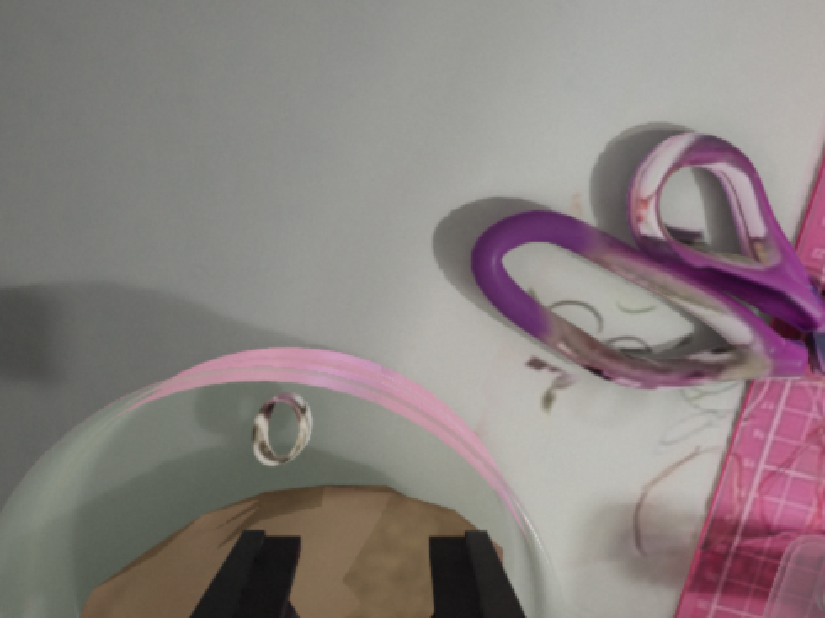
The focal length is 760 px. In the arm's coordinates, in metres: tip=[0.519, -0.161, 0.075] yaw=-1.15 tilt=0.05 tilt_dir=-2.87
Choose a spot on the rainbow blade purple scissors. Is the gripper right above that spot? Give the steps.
Rainbow blade purple scissors: pixel (778, 290)
Where the gripper would land: (377, 432)
Error right in the picture ≈ 0.118 m
Error up in the picture ≈ 0.049 m
Picture right, in the arm's axes = (cos(yaw), sin(yaw)) = (cos(-1.15), sin(-1.15)) = (0.408, -0.913)
Picture up, in the arm's axes = (-sin(yaw), cos(yaw)) = (0.913, 0.408)
Move = error right × picture right + error up × picture up = 0.118 × (0.408, -0.913) + 0.049 × (0.913, 0.408) = (0.093, -0.088) m
Goal = tip + move = (0.519, -0.161) + (0.093, -0.088) = (0.612, -0.249) m
Distance to move = √(0.093² + (-0.088)²) = 0.128 m
Lined up (within 0.02 m)? 0.128 ≥ 0.02, so no
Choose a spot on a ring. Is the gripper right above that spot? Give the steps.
Ring: pixel (260, 448)
Where the gripper would land: (377, 432)
Error right in the picture ≈ -0.035 m
Error up in the picture ≈ -0.001 m
Picture right, in the arm's axes = (cos(yaw), sin(yaw)) = (cos(-1.15), sin(-1.15)) = (0.408, -0.913)
Picture up, in the arm's axes = (-sin(yaw), cos(yaw)) = (0.913, 0.408)
Move = error right × picture right + error up × picture up = -0.035 × (0.408, -0.913) + (-0.001) × (0.913, 0.408) = (-0.015, 0.032) m
Goal = tip + move = (0.519, -0.161) + (-0.015, 0.032) = (0.504, -0.129) m
Distance to move = √((-0.015)² + 0.032²) = 0.035 m
Lined up (within 0.02 m)? 0.035 ≥ 0.02, so no
